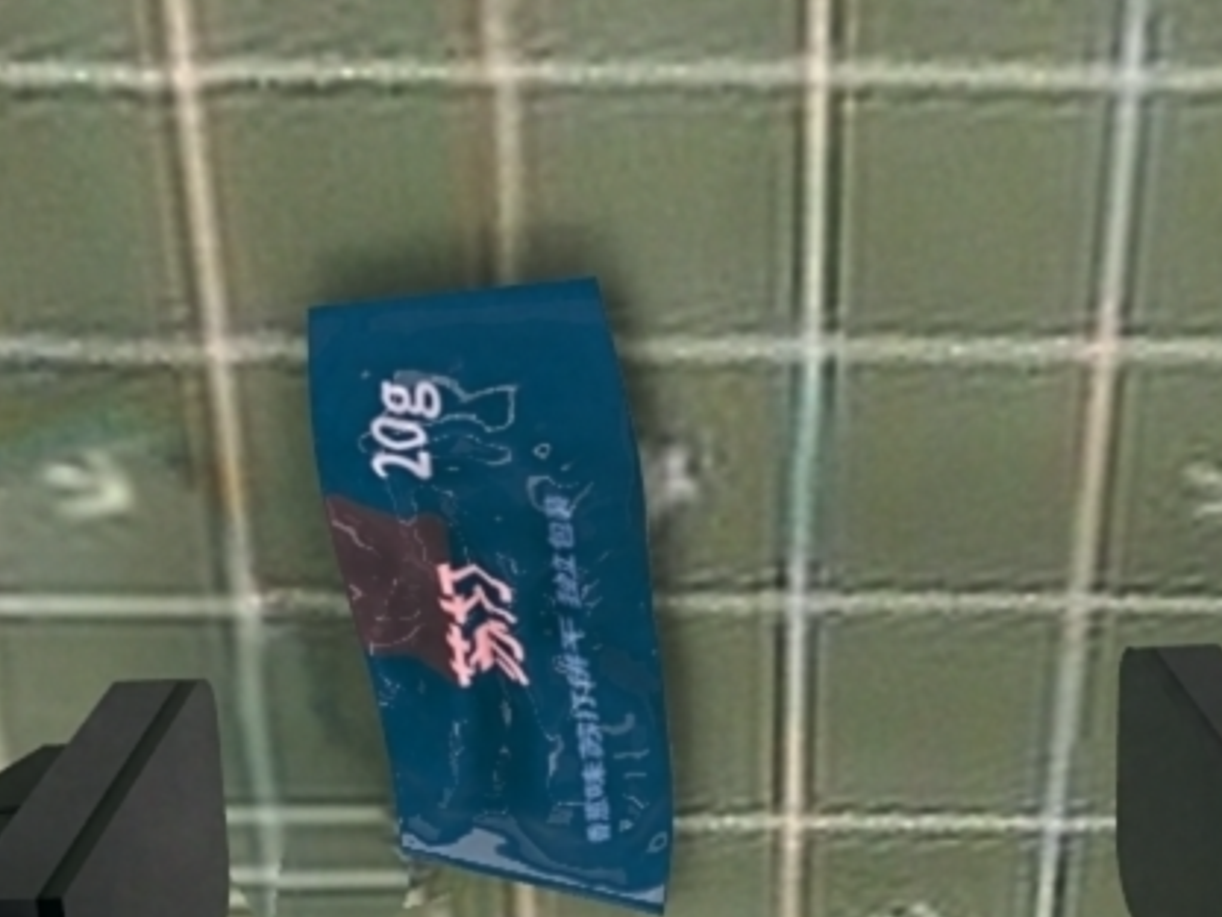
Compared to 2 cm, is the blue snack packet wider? Yes.
